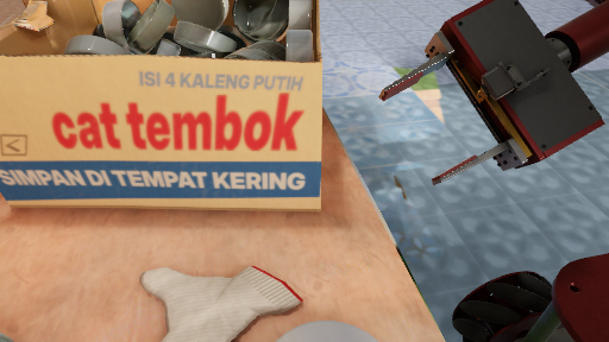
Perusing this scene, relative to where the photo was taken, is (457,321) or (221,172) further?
(457,321)

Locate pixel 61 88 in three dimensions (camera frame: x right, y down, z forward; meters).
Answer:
(-0.235, -0.080, 0.382)

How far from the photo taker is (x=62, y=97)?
38.8 centimetres

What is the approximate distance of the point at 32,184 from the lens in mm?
456

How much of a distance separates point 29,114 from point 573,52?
0.545 meters

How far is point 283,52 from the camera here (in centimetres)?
56.2

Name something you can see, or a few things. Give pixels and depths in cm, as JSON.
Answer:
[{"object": "box cap", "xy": [142, 38], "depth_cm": 63.4}, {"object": "white glove", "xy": [225, 304], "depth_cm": 37.1}]

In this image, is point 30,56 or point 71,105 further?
point 71,105

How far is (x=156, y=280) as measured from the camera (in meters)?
0.389

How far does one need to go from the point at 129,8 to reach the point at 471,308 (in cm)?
76.3

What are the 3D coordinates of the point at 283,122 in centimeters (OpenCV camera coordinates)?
(-2.2, -5.0, 41.0)

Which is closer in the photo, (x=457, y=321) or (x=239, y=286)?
(x=239, y=286)

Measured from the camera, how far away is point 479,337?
0.607m

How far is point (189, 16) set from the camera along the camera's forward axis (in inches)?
26.71

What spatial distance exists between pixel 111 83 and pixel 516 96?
384 millimetres

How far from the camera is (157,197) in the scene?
472 millimetres

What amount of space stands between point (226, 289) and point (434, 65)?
0.983 feet

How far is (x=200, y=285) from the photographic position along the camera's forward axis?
388mm
